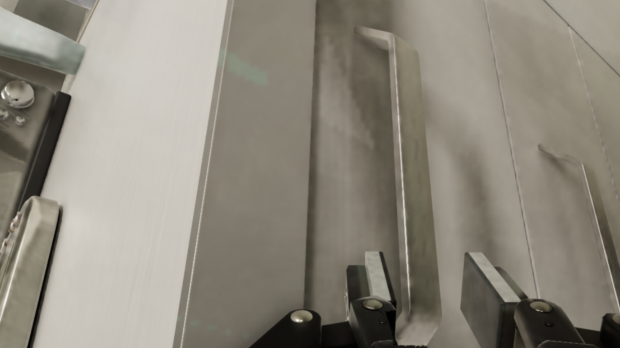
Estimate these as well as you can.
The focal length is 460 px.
The left-right offset of the surface at (466, 41) with respect to the end effector is 7 centimeters right.
The lateral move that lines the hand up with the surface at (192, 30) is 9 centimeters left.
Projected onto the approach axis, the distance from the fingertips to the surface at (192, 30) comes to 4 centimeters.
Depth-wise, along the approach, the surface at (466, 41) lies in front of the fingers by 20 centimeters.
In the pointing direction, the distance still to close between the jaws and the surface at (520, 179) is 16 centimeters.
